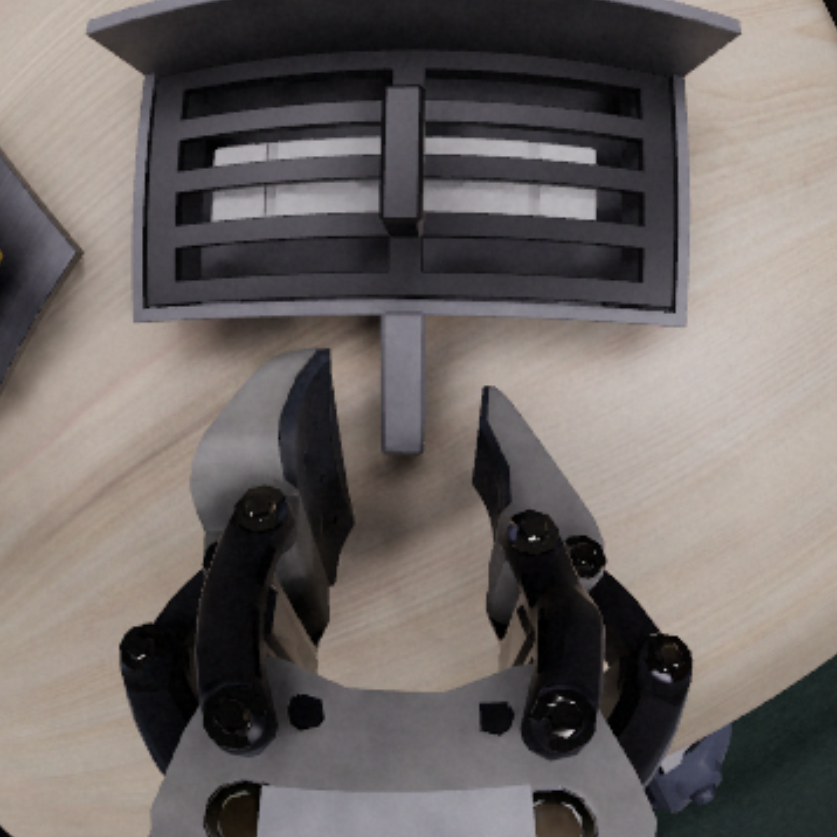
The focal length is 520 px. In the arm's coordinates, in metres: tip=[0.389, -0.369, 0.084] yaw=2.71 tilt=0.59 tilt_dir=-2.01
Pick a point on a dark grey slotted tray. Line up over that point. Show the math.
Dark grey slotted tray: pixel (653, 106)
Spot straight below the gripper: (414, 380)
Error right in the picture ≈ 0.059 m
Error up in the picture ≈ 0.076 m
Picture right, in the arm's axes = (cos(yaw), sin(yaw)) = (cos(2.71), sin(2.71)) = (-0.908, 0.418)
Picture up, in the arm's axes = (-sin(yaw), cos(yaw)) = (-0.418, -0.908)
Move = error right * picture right + error up * picture up = 0.059 * (-0.908, 0.418) + 0.076 * (-0.418, -0.908) = (-0.085, -0.044) m
New position = tip + move = (0.389, -0.369) + (-0.085, -0.044) = (0.304, -0.413) m
Distance to move = sqrt((-0.085)^2 + (-0.044)^2) = 0.096 m
Lined up before the move (within 0.02 m)? 0.096 >= 0.02, so no
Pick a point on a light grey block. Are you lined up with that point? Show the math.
Light grey block: pixel (531, 195)
Spot straight below the gripper: (414, 380)
Error right in the picture ≈ 0.029 m
Error up in the picture ≈ 0.050 m
Picture right, in the arm's axes = (cos(yaw), sin(yaw)) = (cos(2.71), sin(2.71)) = (-0.908, 0.418)
Picture up, in the arm's axes = (-sin(yaw), cos(yaw)) = (-0.418, -0.908)
Move = error right * picture right + error up * picture up = 0.029 * (-0.908, 0.418) + 0.050 * (-0.418, -0.908) = (-0.047, -0.033) m
New position = tip + move = (0.389, -0.369) + (-0.047, -0.033) = (0.342, -0.402) m
Distance to move = sqrt((-0.047)^2 + (-0.033)^2) = 0.057 m
Lined up (within 0.02 m)? 0.057 >= 0.02, so no
